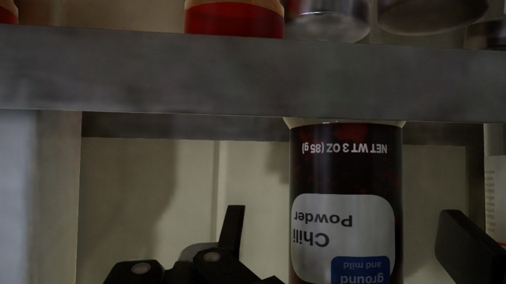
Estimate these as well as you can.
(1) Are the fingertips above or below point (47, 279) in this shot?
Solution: above
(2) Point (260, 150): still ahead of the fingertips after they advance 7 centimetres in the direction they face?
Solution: no
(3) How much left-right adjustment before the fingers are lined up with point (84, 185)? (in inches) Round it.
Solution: left: 5 inches
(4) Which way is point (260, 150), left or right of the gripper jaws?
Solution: left
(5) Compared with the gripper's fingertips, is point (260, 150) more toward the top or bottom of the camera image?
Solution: top
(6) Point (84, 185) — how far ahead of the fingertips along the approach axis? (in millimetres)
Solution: 35 millimetres
